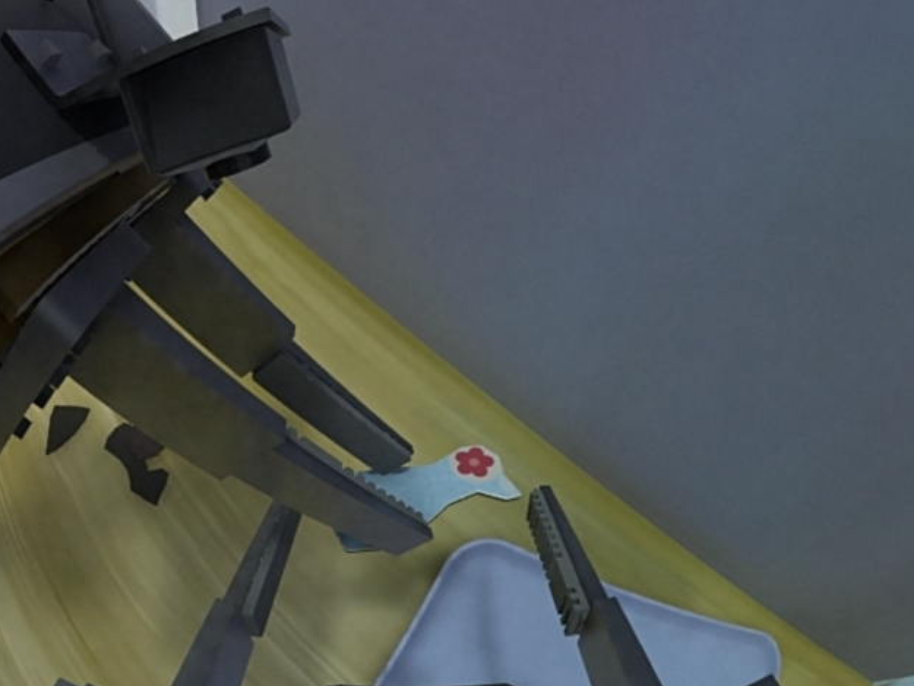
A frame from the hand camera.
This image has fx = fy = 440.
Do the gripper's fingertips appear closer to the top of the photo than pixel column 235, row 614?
Yes.
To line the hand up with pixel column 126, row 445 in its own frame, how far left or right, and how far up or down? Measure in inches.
7.7 inches left, 2.2 inches down.
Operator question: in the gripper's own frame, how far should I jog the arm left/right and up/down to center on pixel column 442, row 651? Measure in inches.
0.6 inches right, 5.6 inches down.
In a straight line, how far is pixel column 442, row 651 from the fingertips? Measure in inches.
About 5.8 inches.
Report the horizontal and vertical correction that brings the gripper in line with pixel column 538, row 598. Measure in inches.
3.1 inches right, 5.3 inches down.
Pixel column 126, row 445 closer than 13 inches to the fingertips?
Yes.
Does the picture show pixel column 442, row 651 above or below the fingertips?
Below.
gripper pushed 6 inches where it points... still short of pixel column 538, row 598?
No.
